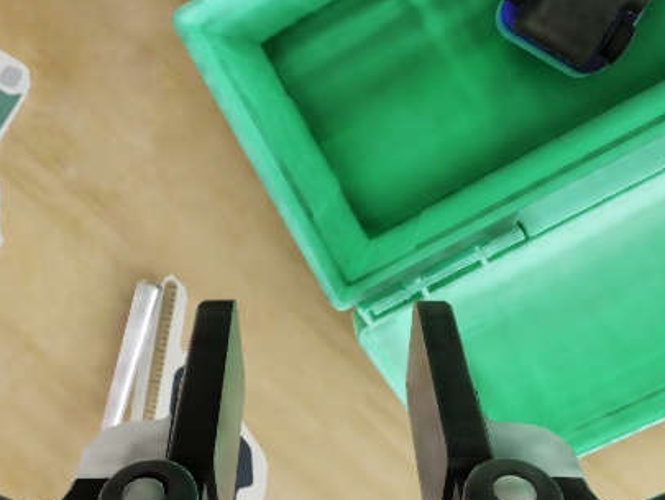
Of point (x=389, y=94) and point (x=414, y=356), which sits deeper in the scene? Point (x=389, y=94)
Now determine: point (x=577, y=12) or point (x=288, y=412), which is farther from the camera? Point (x=288, y=412)
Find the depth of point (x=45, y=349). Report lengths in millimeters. 245 mm
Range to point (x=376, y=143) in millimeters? 220 mm
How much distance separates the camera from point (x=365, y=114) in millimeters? 219 mm
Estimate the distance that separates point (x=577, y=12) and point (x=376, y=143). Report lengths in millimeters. 64 mm
